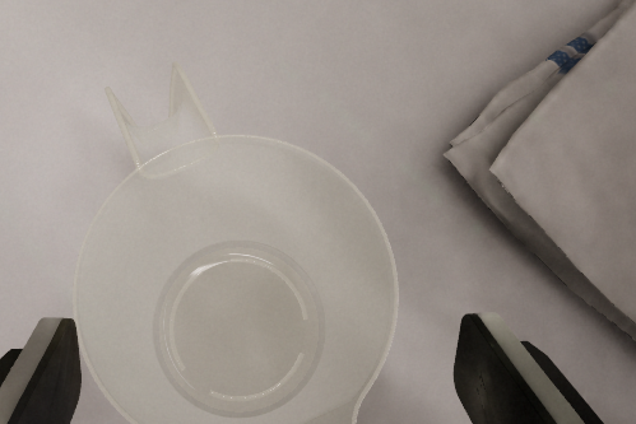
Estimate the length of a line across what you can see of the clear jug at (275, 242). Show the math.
Physical span ≈ 8.2 cm
Opposite edges: (83, 242), (389, 242)
Span in pixels = 389 − 83 = 306 px
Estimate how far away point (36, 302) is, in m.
0.223
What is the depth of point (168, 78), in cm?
26.6
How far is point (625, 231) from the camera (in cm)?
21.3
